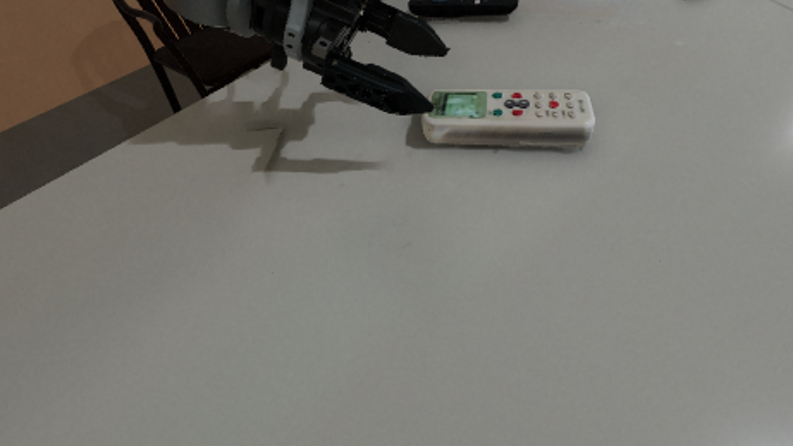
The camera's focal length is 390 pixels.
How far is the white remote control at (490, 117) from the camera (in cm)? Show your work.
Real size ~ 13.0 cm
Edge pixels: (421, 117), (594, 117)
Apparent size = 594 - 421 = 173 px
Depth = focal length * real size / apparent size = 390 * 13.0 / 173 = 29.3 cm
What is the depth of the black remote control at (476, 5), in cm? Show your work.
Real size ~ 13.7 cm
Edge pixels: (408, 7), (517, 5)
Apparent size = sqrt((517 - 408)**2 + (7 - 5)**2) = 109 px
Depth = focal length * real size / apparent size = 390 * 13.7 / 109 = 49.0 cm
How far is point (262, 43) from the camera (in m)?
1.418
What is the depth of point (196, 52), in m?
1.420
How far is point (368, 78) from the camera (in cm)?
26.1
